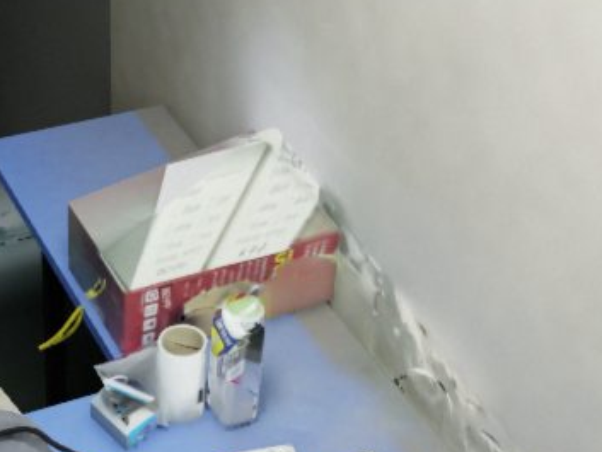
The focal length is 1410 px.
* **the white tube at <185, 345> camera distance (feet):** 5.4
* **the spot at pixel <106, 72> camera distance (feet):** 8.3
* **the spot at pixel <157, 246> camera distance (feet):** 5.7
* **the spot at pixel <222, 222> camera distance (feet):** 5.8
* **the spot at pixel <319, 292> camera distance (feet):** 6.0
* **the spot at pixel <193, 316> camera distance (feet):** 5.7
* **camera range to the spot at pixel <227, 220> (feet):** 5.9
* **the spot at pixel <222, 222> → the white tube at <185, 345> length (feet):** 0.6
